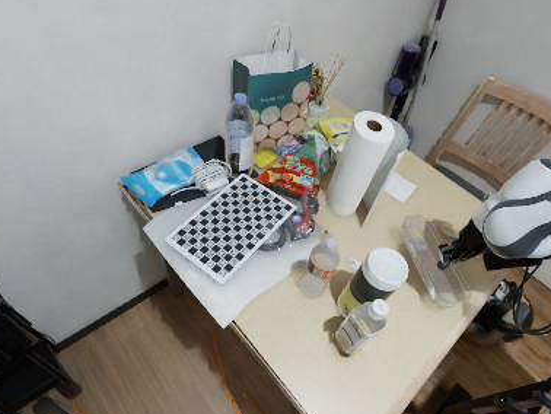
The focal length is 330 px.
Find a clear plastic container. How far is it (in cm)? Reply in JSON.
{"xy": [442, 287], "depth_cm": 81.5}
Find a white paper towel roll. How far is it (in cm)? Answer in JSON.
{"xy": [370, 171], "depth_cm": 83.1}
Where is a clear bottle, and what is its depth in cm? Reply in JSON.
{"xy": [244, 134], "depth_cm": 85.9}
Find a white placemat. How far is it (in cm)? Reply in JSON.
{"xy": [232, 299], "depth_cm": 77.0}
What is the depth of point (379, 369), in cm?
72.3
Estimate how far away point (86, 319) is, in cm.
131.8
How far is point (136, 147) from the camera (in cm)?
92.2
